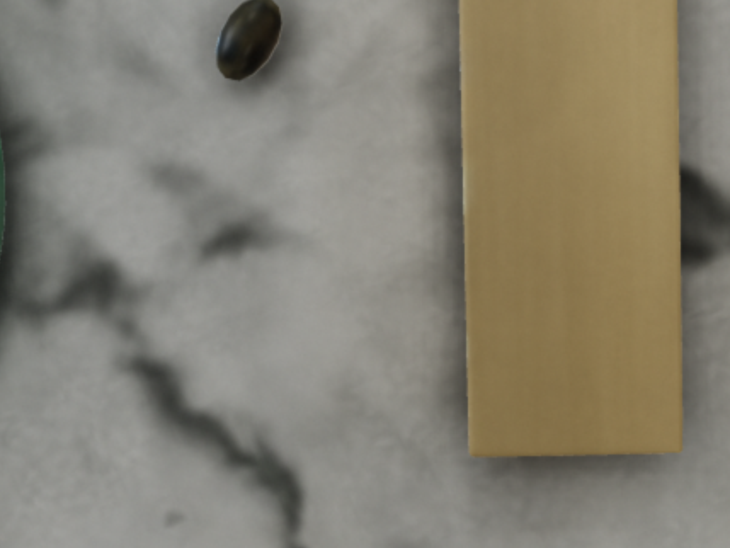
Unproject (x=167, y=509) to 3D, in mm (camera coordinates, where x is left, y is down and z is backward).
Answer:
(26, 31, -152)

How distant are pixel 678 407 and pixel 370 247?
4.4cm

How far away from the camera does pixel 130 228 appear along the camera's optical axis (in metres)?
0.149

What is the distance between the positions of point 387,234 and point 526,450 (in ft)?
0.111

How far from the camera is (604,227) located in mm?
128

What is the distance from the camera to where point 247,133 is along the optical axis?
14.7 centimetres

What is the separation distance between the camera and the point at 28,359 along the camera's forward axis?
0.152m

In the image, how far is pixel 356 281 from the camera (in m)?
0.147

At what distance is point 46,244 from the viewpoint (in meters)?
0.151

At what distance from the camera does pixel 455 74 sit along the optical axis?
0.143m

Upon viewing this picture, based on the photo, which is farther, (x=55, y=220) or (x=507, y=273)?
(x=55, y=220)

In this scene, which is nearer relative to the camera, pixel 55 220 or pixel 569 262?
pixel 569 262

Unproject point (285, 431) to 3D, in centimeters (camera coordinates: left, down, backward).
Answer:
(1.0, 2.1, -15.0)

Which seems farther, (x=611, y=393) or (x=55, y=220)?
(x=55, y=220)

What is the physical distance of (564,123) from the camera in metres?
0.127

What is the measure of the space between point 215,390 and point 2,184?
1.48 inches

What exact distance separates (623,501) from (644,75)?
0.056m

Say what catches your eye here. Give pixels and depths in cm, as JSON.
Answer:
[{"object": "tan wooden block", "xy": [593, 189], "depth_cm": 12.8}]
